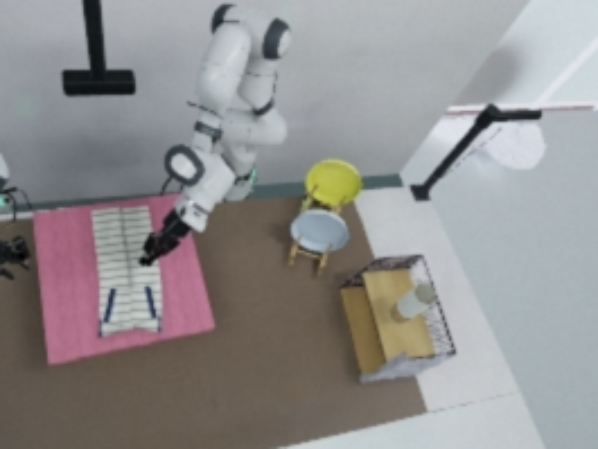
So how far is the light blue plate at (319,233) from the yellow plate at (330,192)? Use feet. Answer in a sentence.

My estimate is 0.5 ft.

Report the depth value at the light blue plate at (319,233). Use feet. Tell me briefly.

Approximately 5.4 ft.

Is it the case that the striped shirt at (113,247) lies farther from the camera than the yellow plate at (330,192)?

No

